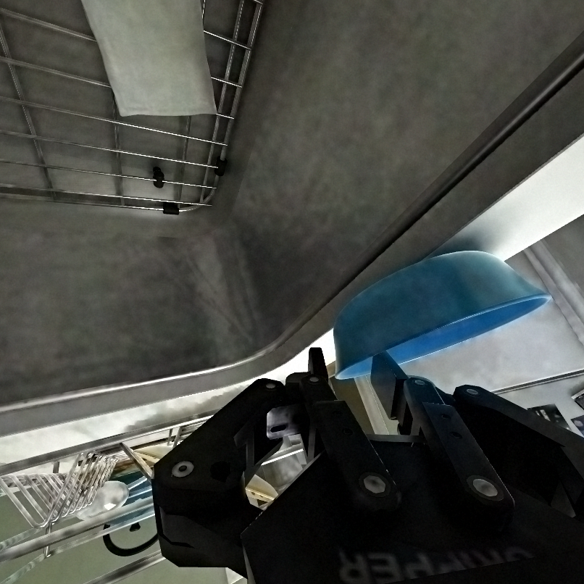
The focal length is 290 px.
camera depth of the blue bowl near (393, 304) ... 133 millimetres
line length the blue bowl near (393, 304) to the spot at (511, 70) ... 96 millimetres
the sink grid near (220, 171) distance from the white sponge near (167, 36) ... 126 millimetres
